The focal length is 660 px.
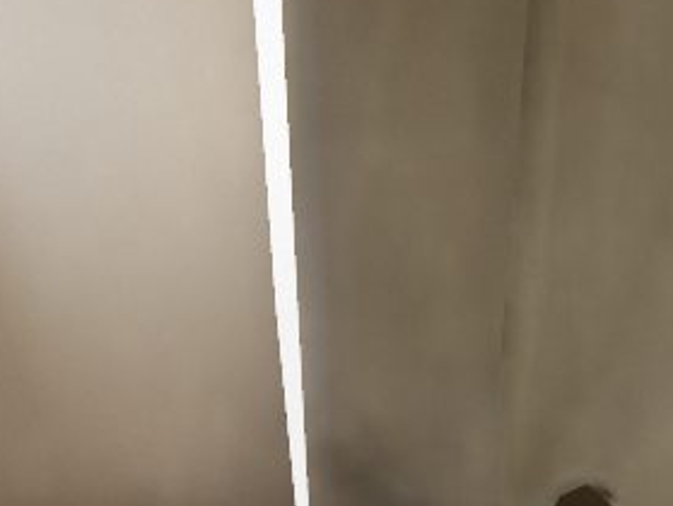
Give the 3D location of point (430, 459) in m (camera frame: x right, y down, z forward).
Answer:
(0.012, 0.027, 0.084)

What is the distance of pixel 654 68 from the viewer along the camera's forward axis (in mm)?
76

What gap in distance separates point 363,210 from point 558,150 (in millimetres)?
25

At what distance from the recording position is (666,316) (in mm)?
86

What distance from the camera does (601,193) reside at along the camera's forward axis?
80mm

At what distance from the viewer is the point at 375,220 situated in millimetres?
74

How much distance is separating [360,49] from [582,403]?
0.183 ft

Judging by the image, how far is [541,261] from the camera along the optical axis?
82 millimetres

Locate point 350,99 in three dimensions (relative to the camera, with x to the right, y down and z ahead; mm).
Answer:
(2, -16, 70)

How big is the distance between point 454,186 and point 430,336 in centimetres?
1.8

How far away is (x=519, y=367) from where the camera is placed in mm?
86

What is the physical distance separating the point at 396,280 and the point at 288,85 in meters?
0.02

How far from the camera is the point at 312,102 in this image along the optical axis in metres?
0.07

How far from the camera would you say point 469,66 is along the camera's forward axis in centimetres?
7.0

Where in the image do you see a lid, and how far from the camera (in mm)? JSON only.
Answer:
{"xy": [377, 222], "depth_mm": 74}
